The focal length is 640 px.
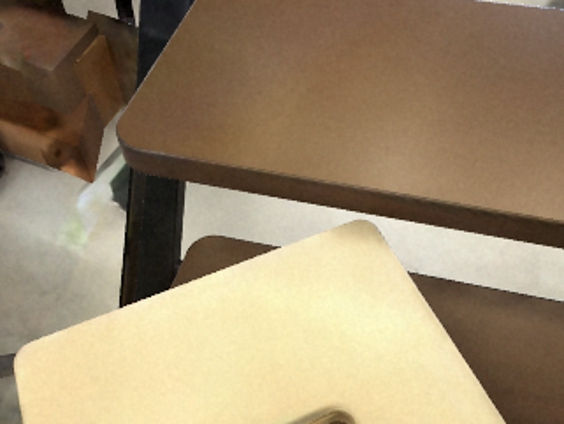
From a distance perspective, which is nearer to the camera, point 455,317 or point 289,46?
point 289,46

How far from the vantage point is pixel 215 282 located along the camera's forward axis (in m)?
0.249

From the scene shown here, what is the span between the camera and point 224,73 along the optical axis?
306 mm

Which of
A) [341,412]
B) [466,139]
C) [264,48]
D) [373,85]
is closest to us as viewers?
[341,412]

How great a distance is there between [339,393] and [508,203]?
3.88 inches

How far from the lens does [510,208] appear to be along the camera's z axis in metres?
0.244

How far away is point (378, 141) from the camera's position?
0.890 ft

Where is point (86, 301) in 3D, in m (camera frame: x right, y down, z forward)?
(-0.371, 0.170, 1.216)

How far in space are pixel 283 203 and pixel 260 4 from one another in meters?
1.006

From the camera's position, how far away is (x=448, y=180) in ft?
0.837

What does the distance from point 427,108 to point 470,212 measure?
6.0 cm

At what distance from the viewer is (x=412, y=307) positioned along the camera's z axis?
9.39 inches

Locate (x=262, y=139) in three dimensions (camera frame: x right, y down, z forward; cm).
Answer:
(-0.8, -3.1, 27.5)

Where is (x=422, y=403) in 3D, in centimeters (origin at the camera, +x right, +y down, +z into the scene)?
(4.8, 6.5, 21.5)

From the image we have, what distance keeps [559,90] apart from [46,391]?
24.9 cm

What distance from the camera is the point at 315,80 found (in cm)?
30.0

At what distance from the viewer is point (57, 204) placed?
1.373 metres

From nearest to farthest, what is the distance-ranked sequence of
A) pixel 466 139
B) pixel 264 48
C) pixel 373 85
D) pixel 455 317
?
1. pixel 466 139
2. pixel 373 85
3. pixel 264 48
4. pixel 455 317

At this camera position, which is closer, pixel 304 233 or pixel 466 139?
pixel 466 139

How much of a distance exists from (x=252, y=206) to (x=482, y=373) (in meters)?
1.022

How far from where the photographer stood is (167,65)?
31.2 centimetres

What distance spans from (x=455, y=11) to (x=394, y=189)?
0.438 feet

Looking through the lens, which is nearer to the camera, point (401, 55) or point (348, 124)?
point (348, 124)
